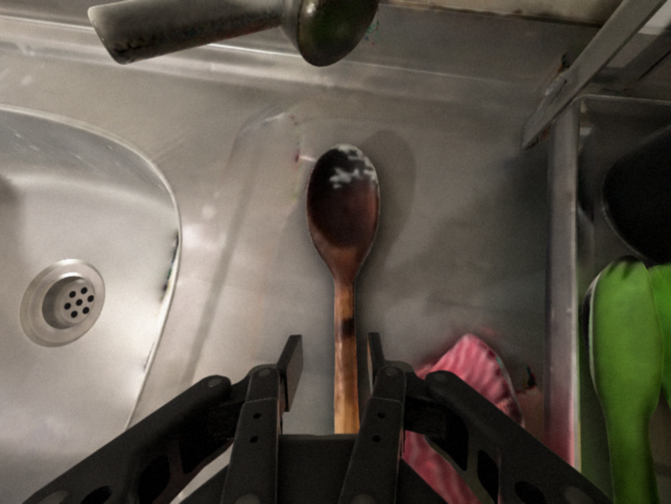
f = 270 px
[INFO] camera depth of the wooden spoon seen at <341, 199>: 20 cm
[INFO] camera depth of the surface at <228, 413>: 11 cm
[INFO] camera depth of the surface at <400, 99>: 22 cm
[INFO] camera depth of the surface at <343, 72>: 22 cm
